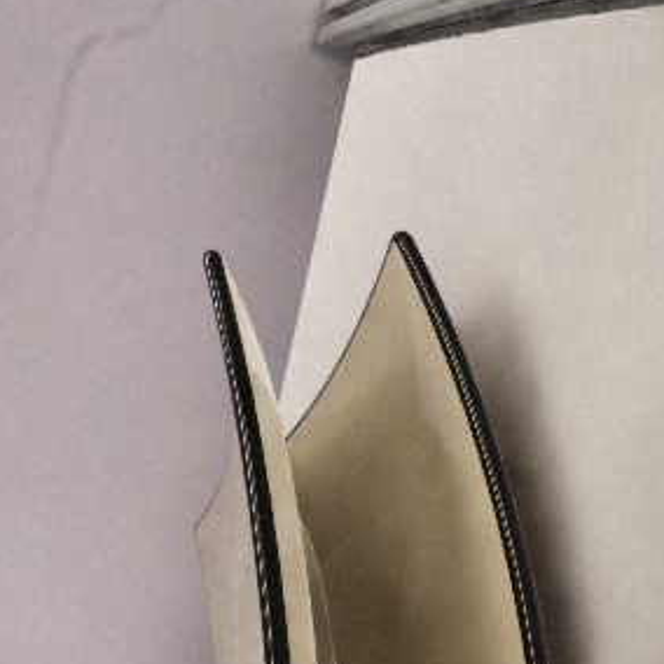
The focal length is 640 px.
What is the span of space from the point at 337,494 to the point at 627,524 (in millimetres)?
115

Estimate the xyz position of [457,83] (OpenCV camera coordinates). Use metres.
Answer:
(0.039, -0.075, 0.181)

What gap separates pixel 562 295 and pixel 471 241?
0.042 metres

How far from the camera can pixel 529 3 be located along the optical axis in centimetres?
18.5

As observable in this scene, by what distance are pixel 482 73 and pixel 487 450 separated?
0.359 ft

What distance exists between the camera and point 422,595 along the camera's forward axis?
0.477 ft

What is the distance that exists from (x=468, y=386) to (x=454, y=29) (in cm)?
17.0

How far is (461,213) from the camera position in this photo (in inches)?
6.78

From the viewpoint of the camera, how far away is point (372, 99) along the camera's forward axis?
244 millimetres

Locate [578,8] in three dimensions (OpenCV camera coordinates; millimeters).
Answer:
(74, -94, 161)

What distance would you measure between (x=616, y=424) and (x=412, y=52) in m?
0.157

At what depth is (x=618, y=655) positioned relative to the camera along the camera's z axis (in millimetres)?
96

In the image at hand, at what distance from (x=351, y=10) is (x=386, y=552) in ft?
0.887

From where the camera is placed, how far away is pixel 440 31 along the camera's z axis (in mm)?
239

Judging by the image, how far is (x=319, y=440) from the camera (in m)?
0.214

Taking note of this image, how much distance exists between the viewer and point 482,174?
0.164 m

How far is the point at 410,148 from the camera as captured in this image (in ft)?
0.680

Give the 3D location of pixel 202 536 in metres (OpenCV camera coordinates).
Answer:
(-0.062, 0.099, 0.292)
